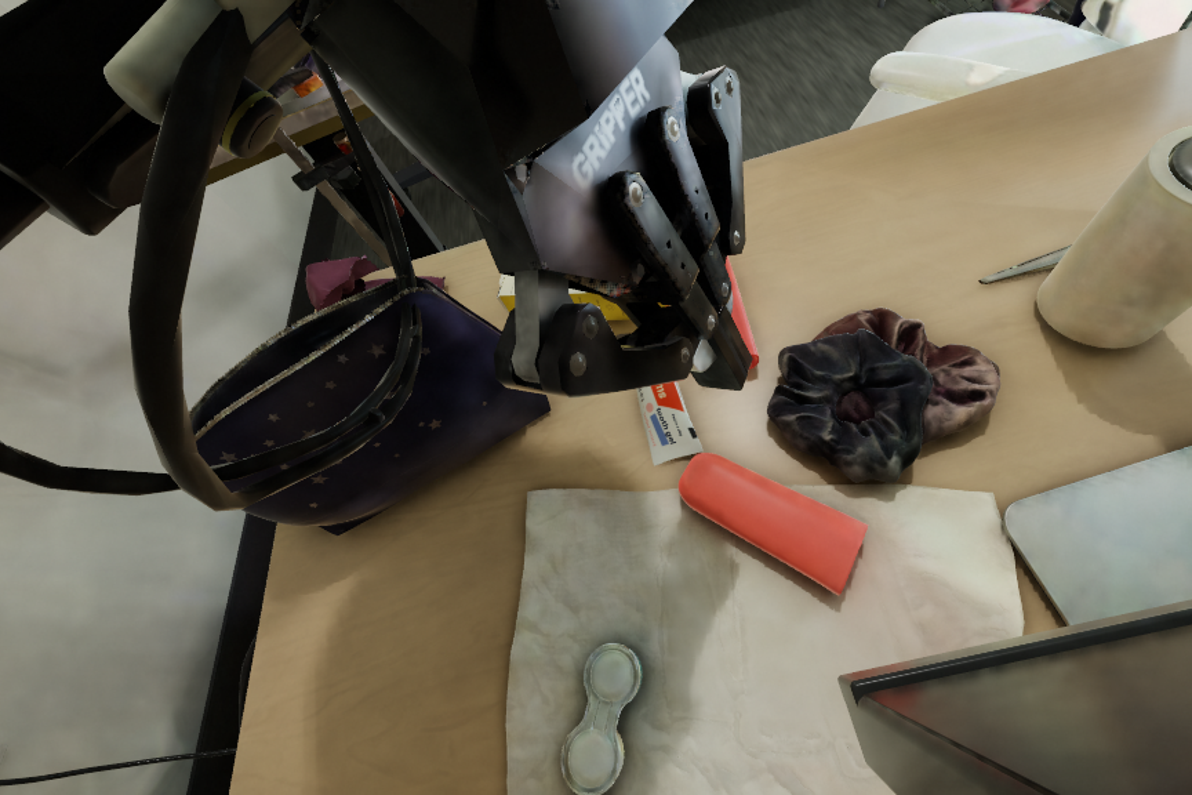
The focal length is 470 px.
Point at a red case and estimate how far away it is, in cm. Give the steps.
Pixel: (796, 537)
Opposite edges: (681, 474), (853, 561)
Apparent size = sqrt((853 - 681)**2 + (561 - 474)**2) = 193 px
Actual size ~ 10.5 cm
Depth = focal length * actual size / apparent size = 470 * 10.5 / 193 = 25.6 cm
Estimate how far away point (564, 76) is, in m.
0.08
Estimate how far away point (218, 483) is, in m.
0.12
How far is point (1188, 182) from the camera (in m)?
0.22
